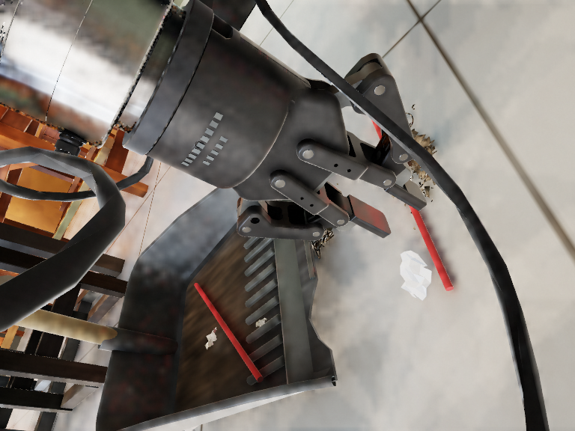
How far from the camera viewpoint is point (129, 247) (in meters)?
1.074

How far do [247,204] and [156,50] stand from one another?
11.3cm

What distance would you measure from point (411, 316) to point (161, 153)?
0.653ft

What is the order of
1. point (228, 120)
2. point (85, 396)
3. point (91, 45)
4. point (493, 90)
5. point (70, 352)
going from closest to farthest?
point (91, 45) → point (228, 120) → point (493, 90) → point (85, 396) → point (70, 352)

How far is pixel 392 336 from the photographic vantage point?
272mm

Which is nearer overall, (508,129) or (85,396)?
(508,129)

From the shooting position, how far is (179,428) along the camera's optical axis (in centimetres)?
36.0

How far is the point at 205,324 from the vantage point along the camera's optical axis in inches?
16.86

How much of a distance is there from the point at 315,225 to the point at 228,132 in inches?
4.23

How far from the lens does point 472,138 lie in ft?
0.924

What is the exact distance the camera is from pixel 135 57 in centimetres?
13.7

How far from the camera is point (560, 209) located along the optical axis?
216 millimetres

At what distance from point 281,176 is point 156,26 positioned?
0.323ft

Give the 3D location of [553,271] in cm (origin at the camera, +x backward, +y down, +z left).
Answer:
(-20.7, 3.0, -14.5)

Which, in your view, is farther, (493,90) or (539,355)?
(493,90)

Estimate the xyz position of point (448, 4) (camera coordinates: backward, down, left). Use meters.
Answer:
(-0.362, -0.203, -0.155)

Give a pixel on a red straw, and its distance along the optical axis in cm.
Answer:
(439, 269), 25.6 cm

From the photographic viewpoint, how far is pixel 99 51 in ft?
0.435
